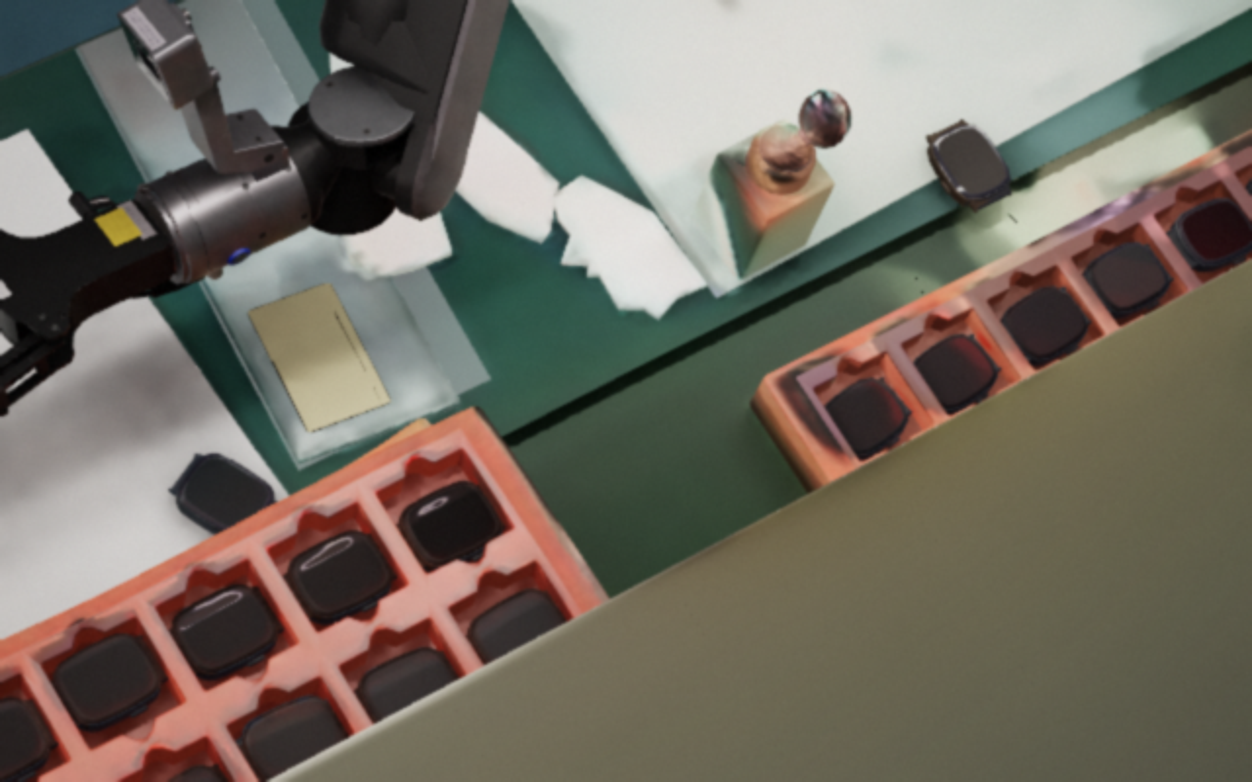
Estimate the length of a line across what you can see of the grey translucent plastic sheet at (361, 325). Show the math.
True size ≈ 13.0 cm
Edges: (252, 384), (437, 285)
Size in the image = √((437 − 252)² + (384 − 285)²) = 210 px
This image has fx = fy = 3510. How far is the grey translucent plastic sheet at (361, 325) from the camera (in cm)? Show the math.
Depth = focal length × true size ÷ size in the image = 3510 × 13.0 ÷ 210 = 217.3 cm
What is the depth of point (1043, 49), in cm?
223.2
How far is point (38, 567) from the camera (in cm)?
194.9
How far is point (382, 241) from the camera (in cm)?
207.8
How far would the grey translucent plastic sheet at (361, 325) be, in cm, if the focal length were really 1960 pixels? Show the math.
Depth = focal length × true size ÷ size in the image = 1960 × 13.0 ÷ 210 = 121.3 cm
